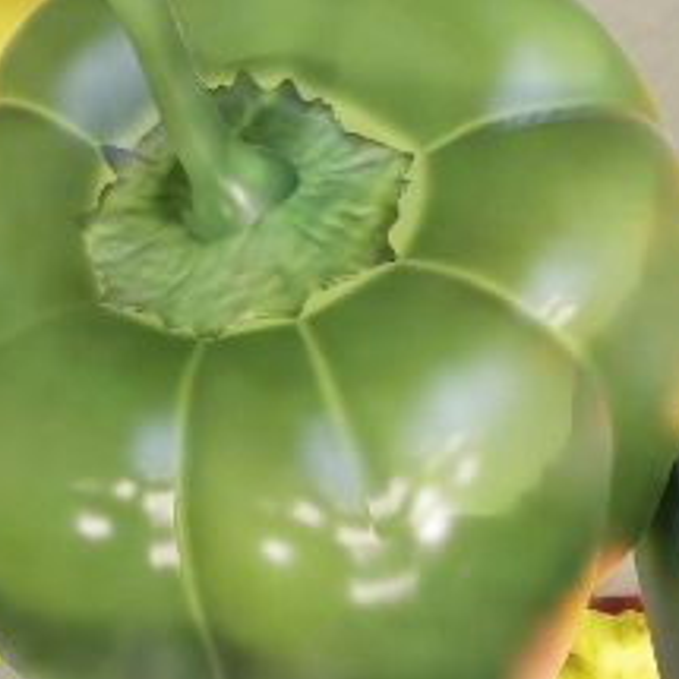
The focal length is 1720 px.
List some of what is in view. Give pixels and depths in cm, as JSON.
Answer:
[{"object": "green bell pepper", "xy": [266, 434], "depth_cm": 13.6}]

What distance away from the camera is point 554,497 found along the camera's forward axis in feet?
0.46

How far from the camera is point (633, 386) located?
0.15 meters

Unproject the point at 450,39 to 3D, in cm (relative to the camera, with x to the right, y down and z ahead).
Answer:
(1.0, -2.8, 15.7)

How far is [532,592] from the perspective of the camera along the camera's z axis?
0.14 metres

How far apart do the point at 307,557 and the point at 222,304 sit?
26mm

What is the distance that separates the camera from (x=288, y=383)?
13.8 cm

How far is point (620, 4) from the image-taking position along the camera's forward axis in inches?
13.33

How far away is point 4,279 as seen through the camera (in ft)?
0.49

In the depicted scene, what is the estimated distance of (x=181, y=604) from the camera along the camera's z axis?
14.6 cm

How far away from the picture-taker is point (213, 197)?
154 mm

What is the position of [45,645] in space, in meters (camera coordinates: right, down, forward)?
(-0.026, 0.027, 0.155)
